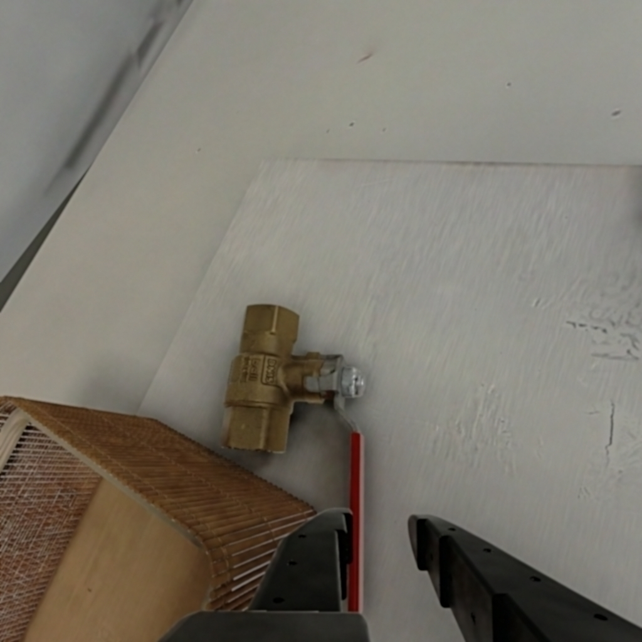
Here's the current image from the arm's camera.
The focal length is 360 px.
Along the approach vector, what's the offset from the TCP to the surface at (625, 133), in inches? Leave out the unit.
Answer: 2.4
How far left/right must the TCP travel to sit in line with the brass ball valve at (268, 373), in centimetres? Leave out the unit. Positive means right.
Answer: -2.8
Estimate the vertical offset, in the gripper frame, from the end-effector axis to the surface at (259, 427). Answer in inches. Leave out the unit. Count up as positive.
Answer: 0.5
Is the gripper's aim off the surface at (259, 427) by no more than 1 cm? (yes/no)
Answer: No.
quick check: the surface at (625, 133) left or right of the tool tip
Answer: right
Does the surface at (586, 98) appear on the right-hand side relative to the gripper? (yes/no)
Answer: Yes.
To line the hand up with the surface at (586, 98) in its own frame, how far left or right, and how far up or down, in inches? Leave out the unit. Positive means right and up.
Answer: [4.9, 6.5]
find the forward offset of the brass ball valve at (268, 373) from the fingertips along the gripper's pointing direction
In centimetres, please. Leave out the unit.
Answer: 5.1
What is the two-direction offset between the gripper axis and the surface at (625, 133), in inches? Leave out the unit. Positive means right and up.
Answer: [5.2, 5.6]
